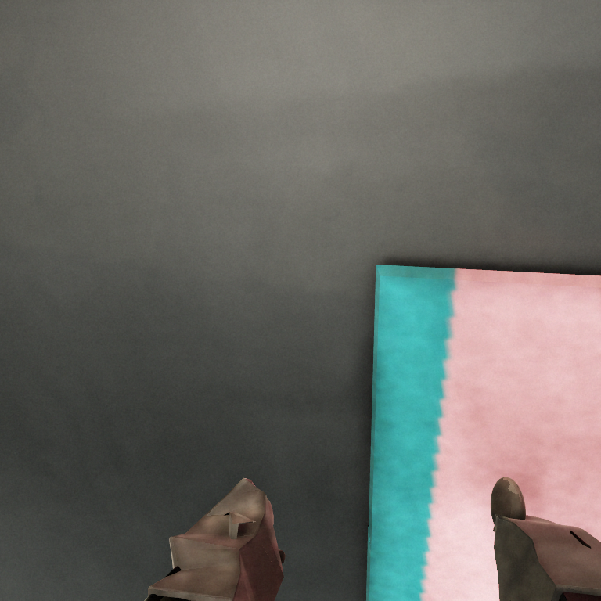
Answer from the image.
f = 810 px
### left or right of the jaws: the point at (x=44, y=122)
The point at (x=44, y=122)? left.

### The point at (x=408, y=377): still ahead of the fingertips after they advance 34 mm in the direction they face? (yes/no)
no

### Robot, how far up or down in your own frame do you need to shift to line up with the point at (x=44, y=122)?
That's 60 mm up, gripper frame.

